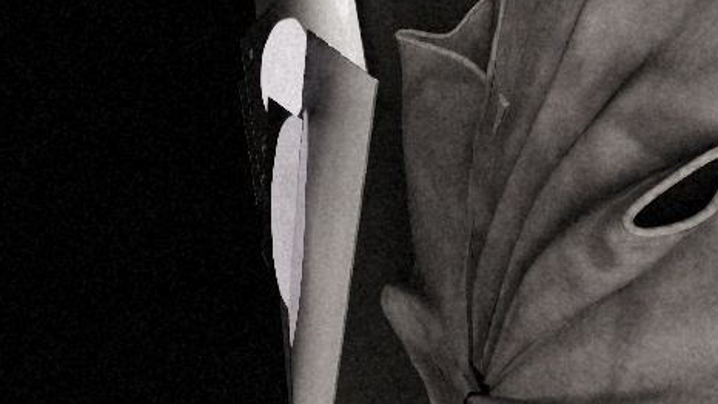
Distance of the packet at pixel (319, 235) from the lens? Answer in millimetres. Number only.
105

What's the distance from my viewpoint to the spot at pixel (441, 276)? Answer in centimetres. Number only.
26.3

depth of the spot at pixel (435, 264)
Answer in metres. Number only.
0.267

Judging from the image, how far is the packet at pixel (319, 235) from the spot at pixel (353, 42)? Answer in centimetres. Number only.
25.8

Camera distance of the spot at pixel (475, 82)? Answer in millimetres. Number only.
241

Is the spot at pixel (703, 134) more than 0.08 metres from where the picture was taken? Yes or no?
Yes.

